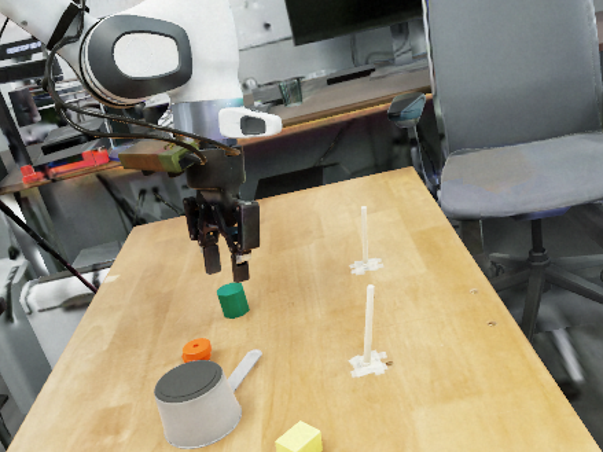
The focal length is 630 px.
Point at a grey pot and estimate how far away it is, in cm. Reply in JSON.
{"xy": [206, 419], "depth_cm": 64.0}
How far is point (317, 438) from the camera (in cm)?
58.9
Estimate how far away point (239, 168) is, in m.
0.78
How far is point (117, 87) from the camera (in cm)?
68.9
